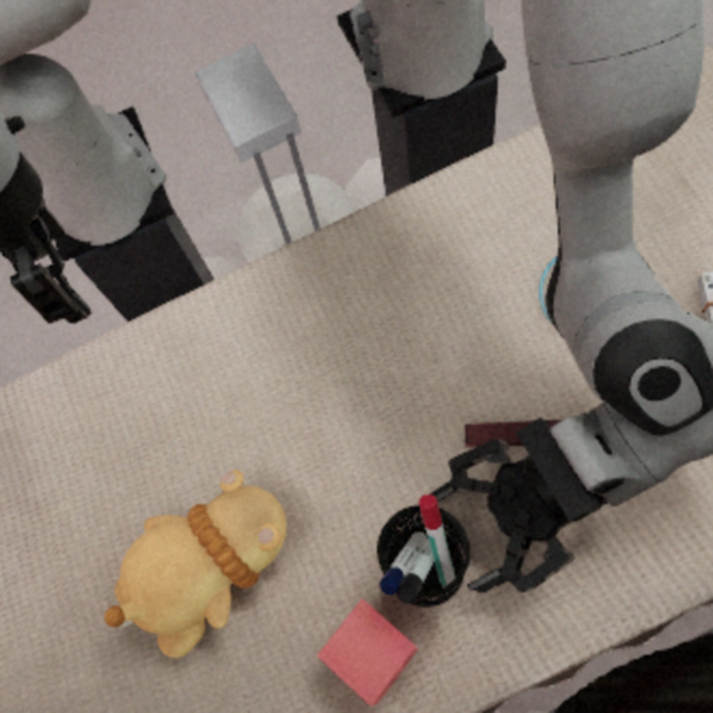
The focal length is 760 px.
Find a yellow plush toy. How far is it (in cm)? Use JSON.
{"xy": [166, 604], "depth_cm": 77.1}
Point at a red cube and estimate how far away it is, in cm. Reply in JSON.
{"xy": [382, 645], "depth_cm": 74.0}
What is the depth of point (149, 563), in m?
0.778
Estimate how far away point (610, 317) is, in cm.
62.2
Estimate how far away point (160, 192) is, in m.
1.062
